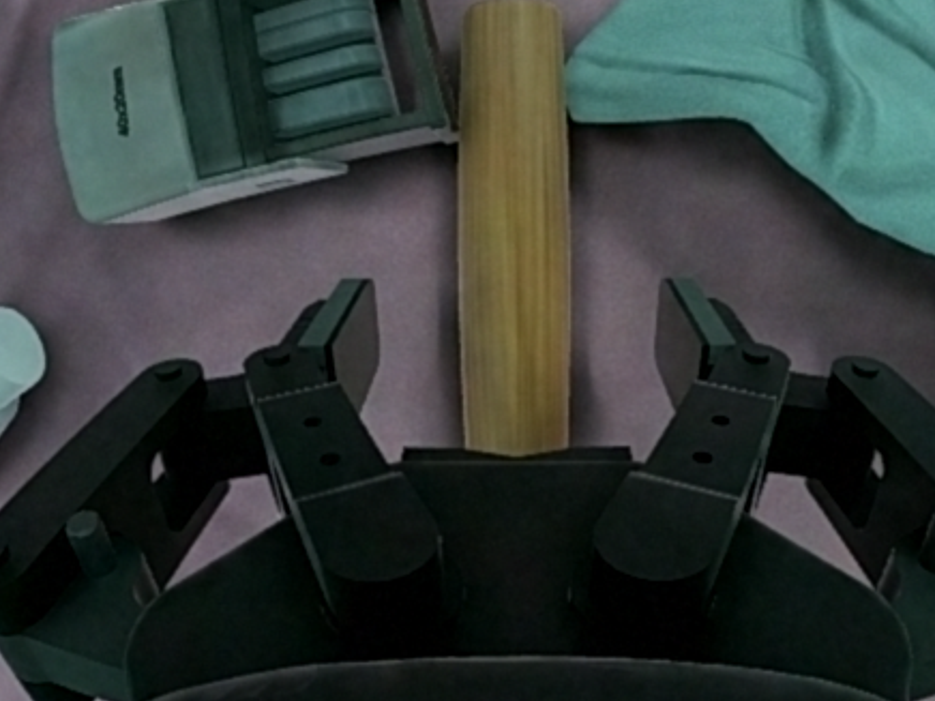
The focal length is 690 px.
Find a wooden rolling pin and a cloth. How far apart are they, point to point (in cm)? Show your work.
Wooden rolling pin: at (509, 163), depth ≈ 16.8 cm
Cloth: at (850, 13), depth ≈ 17.8 cm
Offset in the image plane ≈ 11.2 cm
Depth offset = 17.8 − 16.8 = 1.0 cm
Straight-line distance = √(offset in the image plane² + depth offset²) = √(11.2² + 1.0²) = 11.2 cm
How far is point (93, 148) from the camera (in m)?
0.154
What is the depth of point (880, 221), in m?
0.144
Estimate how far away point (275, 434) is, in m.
0.081
